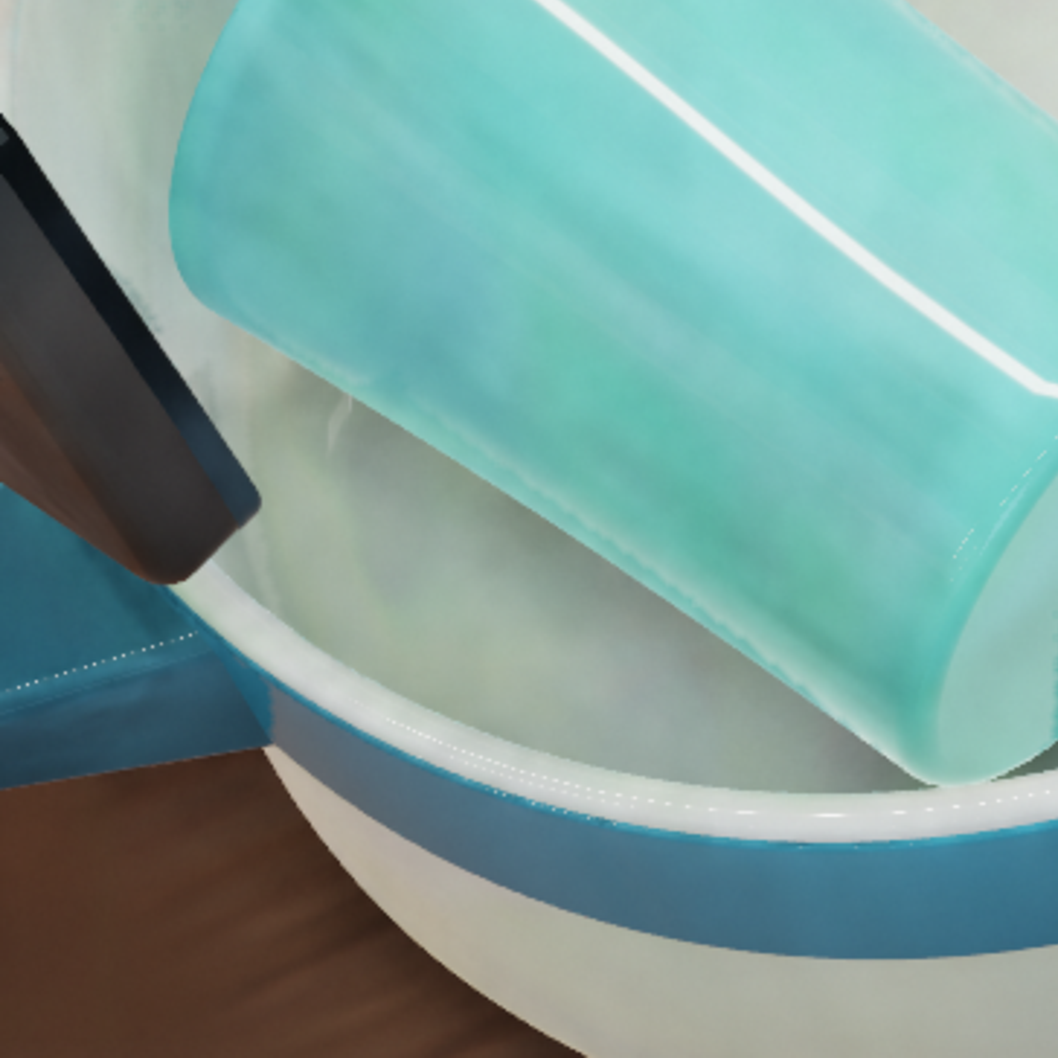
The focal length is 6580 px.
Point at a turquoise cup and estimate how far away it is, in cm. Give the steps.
Position in the image: (675, 181)
Endpoints: (562, 528), (909, 6)
Span in the image = √((909 − 562)² + (528 − 6)²) = 627 px
True span ≈ 4.2 cm
Depth = focal length × true span / span in the image = 6580 × 4.2 / 627 = 44.1 cm
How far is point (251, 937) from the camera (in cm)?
46.0
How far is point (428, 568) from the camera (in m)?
0.47
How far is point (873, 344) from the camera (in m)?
0.43
